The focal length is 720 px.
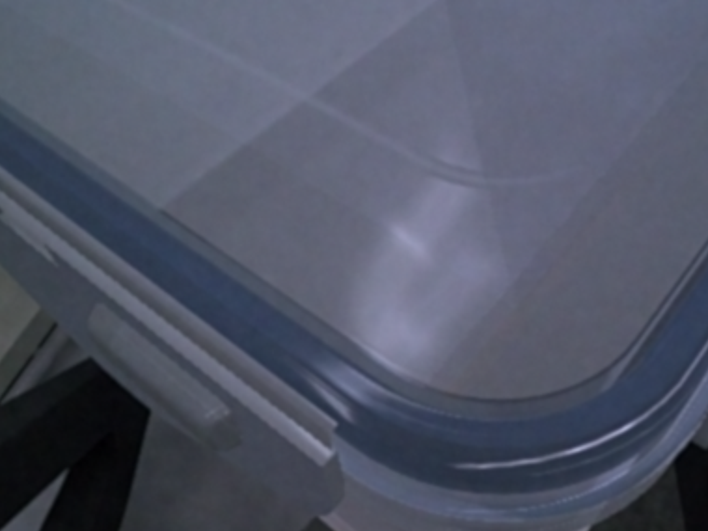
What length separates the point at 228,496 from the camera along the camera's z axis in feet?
0.529

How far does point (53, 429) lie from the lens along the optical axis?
8.7 cm

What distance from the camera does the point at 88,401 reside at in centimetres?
9.6

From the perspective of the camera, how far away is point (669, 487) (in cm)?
77.4

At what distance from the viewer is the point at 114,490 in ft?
0.348

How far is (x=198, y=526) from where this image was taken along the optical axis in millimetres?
158

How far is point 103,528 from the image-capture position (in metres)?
0.103
